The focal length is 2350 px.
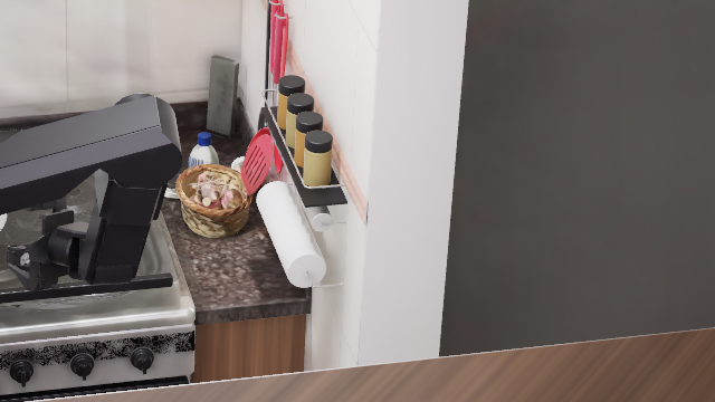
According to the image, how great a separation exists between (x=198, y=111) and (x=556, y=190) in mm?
774

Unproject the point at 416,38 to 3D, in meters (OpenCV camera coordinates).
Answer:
(0.083, -0.230, 3.324)

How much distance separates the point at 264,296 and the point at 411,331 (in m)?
0.38

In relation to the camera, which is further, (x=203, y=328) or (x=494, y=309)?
(x=494, y=309)

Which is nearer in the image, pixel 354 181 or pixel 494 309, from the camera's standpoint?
pixel 354 181

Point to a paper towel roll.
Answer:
[279, 227]

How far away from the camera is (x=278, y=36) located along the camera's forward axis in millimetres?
3904

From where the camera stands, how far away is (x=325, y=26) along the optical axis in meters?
3.62

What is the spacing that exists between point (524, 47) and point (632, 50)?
224 mm

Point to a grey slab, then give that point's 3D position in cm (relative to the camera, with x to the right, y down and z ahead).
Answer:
[217,123], at (-25.8, -14.3, 433.1)

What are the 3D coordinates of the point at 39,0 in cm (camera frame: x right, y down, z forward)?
(-56.2, -35.5, 415.8)

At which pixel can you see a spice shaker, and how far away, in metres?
(314, 159), 3.568 metres

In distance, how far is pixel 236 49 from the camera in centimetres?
431.3

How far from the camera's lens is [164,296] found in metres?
3.82

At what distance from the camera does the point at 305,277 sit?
3675 millimetres

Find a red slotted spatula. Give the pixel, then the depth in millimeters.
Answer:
(264, 140), 4034 millimeters

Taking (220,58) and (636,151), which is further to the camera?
(636,151)

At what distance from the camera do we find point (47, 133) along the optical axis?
3313 millimetres

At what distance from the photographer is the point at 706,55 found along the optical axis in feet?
15.07

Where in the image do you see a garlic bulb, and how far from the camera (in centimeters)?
(207, 188), 404.1 centimeters

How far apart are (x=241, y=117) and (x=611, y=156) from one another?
0.80m

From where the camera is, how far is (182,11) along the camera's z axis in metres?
4.24

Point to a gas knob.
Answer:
(139, 354)
